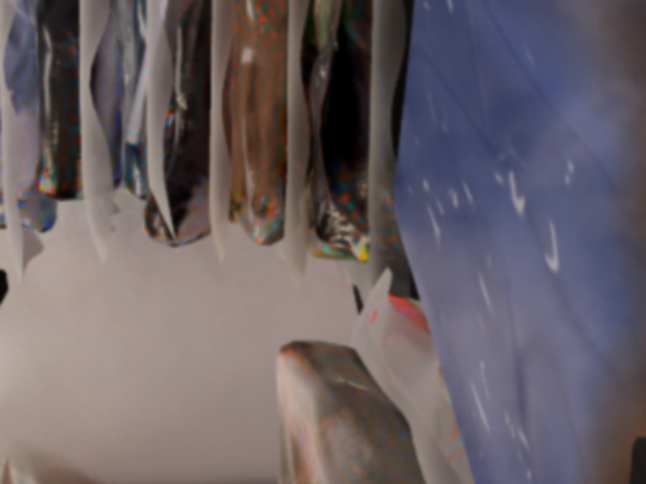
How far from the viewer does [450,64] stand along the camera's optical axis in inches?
12.17

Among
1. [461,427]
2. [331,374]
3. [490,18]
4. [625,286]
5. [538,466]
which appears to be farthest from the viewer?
[331,374]

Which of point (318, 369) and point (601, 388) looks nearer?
point (601, 388)

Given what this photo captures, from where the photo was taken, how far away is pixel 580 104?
0.683ft

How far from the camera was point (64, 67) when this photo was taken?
57.6 centimetres

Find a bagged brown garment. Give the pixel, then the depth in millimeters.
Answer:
(270,59), 552 millimeters

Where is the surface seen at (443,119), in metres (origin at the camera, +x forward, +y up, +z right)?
(0.317, 0.035, 0.034)

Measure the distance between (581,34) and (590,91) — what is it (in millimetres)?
10

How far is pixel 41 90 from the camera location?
579 millimetres

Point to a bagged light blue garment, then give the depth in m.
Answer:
(140, 124), 0.590 m

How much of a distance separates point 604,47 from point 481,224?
3.77 inches

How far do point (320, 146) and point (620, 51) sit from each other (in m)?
0.359

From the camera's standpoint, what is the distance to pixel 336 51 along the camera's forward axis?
0.535 m

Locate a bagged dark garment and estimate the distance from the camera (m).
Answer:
(96,93), 0.589 m

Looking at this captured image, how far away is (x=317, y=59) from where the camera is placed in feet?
1.820

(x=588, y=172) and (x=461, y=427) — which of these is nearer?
(x=588, y=172)

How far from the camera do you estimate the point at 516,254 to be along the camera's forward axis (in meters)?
0.254

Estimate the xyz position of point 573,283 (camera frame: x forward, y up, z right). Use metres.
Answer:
(0.218, -0.008, 0.048)

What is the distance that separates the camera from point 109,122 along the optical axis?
1.953ft
